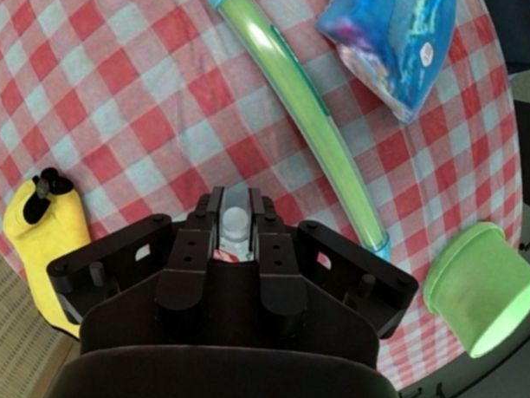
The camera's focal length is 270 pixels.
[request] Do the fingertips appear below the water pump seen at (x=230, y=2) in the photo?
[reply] Yes.
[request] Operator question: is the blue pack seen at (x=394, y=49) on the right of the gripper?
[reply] Yes
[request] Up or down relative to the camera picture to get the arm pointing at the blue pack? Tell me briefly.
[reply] In the picture, up.
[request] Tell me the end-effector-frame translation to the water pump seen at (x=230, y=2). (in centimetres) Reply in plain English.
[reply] Should be 0.4 centimetres to the left, 12.9 centimetres up and 4.1 centimetres forward.
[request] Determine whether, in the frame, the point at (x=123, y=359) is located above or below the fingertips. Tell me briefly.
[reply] The point at (x=123, y=359) appears below the fingertips in the frame.
